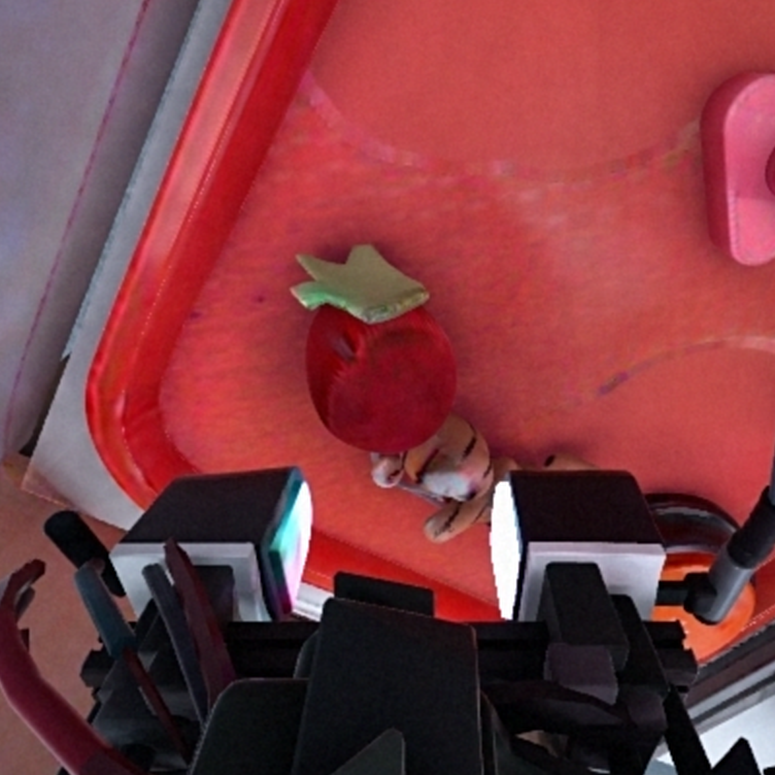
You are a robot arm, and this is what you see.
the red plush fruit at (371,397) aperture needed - 4 cm
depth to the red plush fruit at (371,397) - 14 cm
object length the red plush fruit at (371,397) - 6 cm
